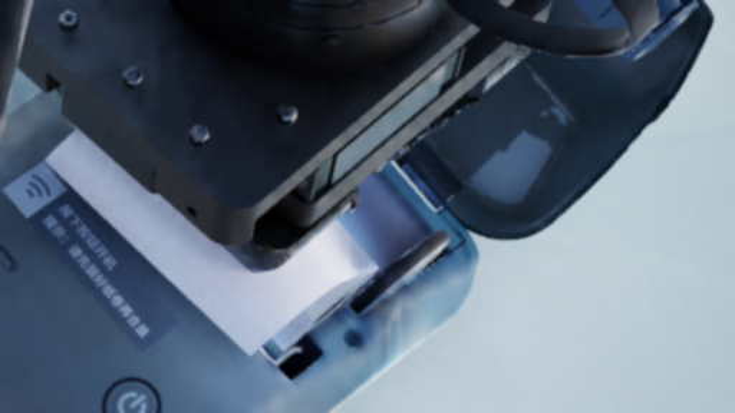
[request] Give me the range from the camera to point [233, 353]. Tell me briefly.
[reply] Somewhere near 21.4 in.
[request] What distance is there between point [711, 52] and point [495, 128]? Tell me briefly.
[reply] 6.1 in
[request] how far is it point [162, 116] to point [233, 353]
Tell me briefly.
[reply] It's about 3.1 in.
